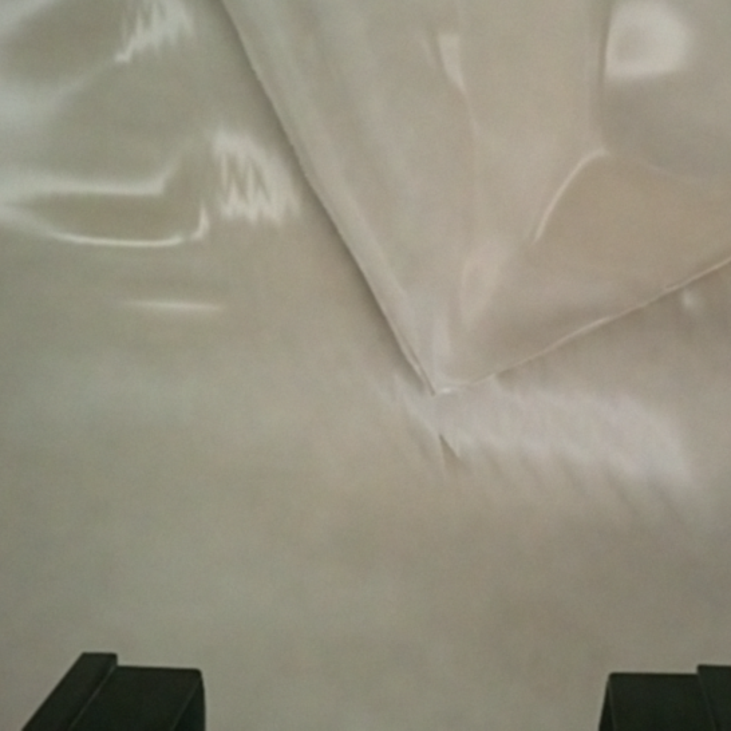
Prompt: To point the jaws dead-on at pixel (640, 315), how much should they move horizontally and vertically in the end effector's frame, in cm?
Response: right 4.5 centimetres, up 1.8 centimetres

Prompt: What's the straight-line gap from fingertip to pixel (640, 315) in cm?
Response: about 19.6 centimetres

